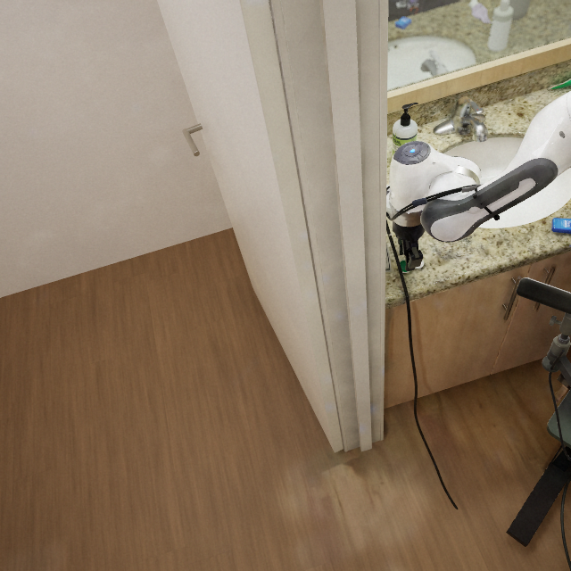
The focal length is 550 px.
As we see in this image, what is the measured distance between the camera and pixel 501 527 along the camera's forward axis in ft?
5.764

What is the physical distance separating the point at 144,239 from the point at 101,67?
0.866 meters

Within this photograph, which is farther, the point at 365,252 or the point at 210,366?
the point at 210,366

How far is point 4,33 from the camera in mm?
1711

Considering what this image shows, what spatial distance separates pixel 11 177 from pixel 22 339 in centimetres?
74.5

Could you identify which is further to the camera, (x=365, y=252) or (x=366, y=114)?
(x=365, y=252)

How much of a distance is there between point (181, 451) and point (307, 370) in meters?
0.698

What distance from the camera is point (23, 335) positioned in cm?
245.8

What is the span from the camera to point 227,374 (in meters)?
2.207

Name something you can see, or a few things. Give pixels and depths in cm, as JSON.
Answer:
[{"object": "sink faucet", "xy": [465, 106], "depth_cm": 154.0}, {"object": "metal tap", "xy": [480, 130], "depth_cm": 150.2}]

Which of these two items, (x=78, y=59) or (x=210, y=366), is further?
(x=210, y=366)

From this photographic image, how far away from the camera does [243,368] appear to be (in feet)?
7.259

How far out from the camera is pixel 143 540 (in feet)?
6.197

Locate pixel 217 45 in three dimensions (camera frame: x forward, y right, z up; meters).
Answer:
(0.876, -0.108, 0.381)

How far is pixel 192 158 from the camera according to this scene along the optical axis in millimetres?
2271

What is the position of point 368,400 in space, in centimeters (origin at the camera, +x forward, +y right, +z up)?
(160.1, 24.0, -33.3)

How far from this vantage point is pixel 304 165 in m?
0.853

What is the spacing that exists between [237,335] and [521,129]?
4.299 feet
